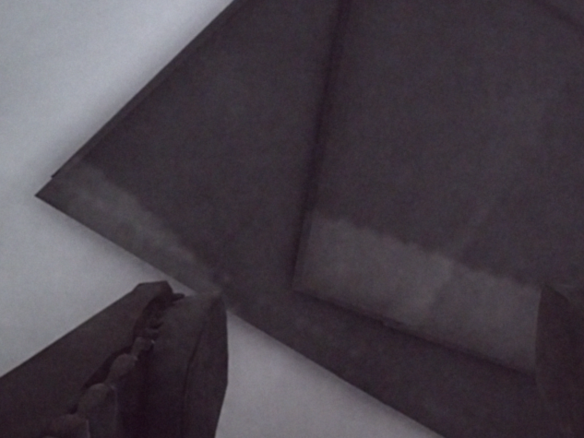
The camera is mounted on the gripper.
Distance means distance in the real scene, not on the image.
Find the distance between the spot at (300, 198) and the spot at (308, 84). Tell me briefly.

Looks like 2.0cm.

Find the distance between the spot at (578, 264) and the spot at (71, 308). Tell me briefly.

Looks like 9.3cm.

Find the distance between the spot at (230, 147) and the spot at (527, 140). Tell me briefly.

Looks like 5.3cm.

